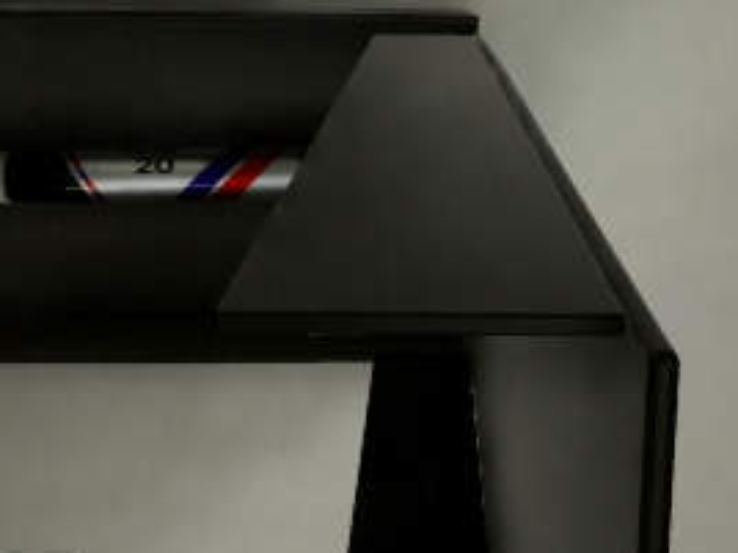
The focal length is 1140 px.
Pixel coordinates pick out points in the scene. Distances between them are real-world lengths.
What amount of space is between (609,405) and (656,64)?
10.77 inches

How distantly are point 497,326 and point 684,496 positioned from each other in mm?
322

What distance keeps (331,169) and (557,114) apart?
23.1 cm

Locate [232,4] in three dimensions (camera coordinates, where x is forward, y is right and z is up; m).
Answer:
(0.326, -0.039, 0.079)

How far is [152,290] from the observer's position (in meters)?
0.348

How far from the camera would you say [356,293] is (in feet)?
0.248

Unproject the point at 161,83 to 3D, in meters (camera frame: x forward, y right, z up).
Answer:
(0.331, -0.060, 0.056)

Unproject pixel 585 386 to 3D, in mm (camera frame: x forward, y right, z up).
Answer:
(89, 17, -9)

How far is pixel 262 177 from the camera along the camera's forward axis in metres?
0.321

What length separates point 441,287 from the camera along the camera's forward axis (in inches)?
3.02

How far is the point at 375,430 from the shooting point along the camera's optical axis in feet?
0.864

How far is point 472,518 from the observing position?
0.224 m

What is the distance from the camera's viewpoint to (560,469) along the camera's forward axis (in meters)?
0.104

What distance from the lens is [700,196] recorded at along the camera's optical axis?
1.127 ft

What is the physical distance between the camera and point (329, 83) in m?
0.331

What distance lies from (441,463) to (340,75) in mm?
132

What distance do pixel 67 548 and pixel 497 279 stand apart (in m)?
0.326
